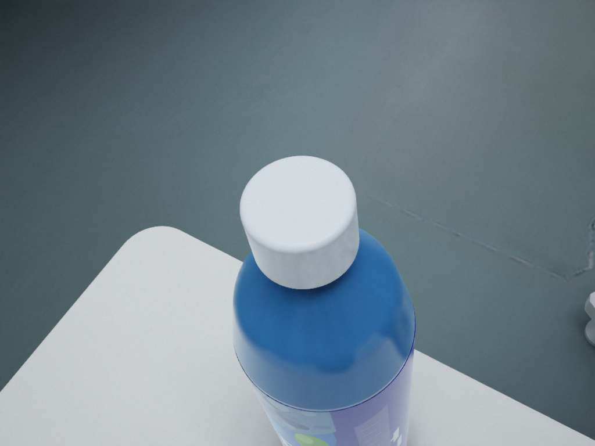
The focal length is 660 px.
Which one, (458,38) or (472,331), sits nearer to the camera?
(472,331)

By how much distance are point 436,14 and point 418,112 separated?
0.33 metres

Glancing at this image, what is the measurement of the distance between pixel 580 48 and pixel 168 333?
1.43 metres

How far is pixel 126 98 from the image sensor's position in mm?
1639

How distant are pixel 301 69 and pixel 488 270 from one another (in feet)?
2.26

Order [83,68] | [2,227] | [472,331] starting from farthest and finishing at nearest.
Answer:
[83,68], [2,227], [472,331]

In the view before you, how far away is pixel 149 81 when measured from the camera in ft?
5.45

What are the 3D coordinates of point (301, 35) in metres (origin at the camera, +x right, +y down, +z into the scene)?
(0.011, -0.480, 1.686)

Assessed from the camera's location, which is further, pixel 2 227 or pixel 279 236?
pixel 2 227

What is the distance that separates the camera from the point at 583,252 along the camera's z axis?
126.0 cm

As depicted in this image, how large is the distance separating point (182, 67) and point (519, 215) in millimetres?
905

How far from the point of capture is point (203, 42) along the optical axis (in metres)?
1.72

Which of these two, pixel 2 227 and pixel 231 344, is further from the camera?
pixel 2 227

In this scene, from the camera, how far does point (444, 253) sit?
50.98 inches

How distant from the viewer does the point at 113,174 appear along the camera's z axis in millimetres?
1509

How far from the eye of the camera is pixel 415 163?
1423 mm

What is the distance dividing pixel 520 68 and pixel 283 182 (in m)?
1.48

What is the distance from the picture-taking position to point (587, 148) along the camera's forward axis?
139.0cm

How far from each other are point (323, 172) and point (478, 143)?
130.6 cm

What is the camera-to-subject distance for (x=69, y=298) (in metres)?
1.34

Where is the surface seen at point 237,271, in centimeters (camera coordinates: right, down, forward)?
(-4.1, 3.3, 45.1)

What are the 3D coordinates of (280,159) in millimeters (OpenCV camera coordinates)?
(-5, -19, 198)

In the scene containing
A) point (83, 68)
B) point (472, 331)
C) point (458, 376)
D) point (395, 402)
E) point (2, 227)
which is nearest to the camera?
point (395, 402)
